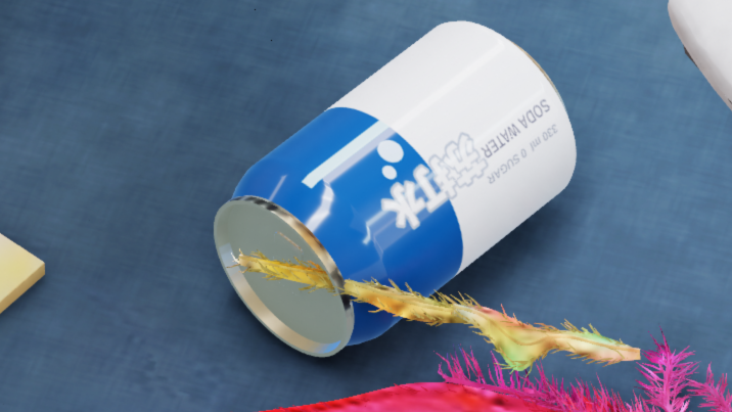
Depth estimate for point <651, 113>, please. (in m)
The camera is 1.53 metres from point <651, 113>.
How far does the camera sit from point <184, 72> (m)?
Maybe 1.54 metres.
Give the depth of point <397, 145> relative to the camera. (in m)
1.43 metres, roughly.
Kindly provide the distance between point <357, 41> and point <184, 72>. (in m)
Close to 0.06 metres.
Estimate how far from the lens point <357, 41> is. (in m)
Roughly 1.55 metres from the viewpoint.
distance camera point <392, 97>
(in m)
Maybe 1.44 metres.
